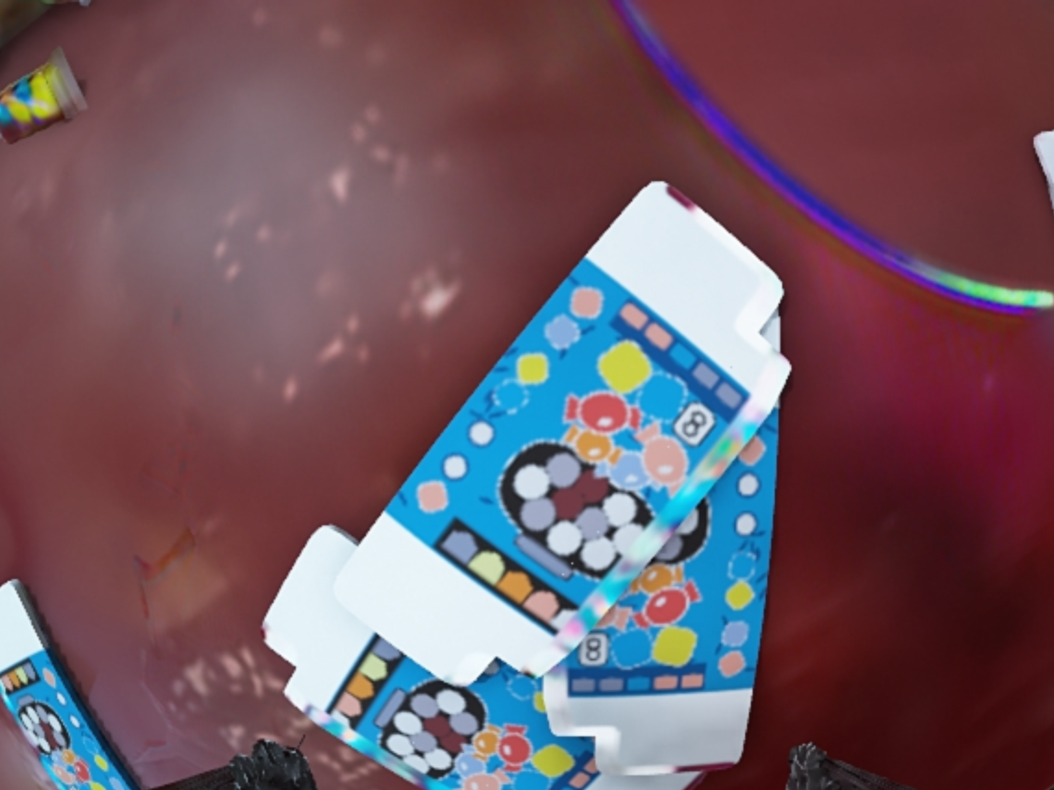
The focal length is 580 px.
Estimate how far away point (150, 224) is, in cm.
13.6
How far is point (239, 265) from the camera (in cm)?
13.8
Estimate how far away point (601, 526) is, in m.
0.140
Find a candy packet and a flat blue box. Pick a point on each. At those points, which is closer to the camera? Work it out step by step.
Candy packet: at (43, 98), depth ≈ 11.7 cm
Flat blue box: at (546, 476), depth ≈ 13.8 cm
Depths: 11.7 < 13.8
Closer to the camera: candy packet
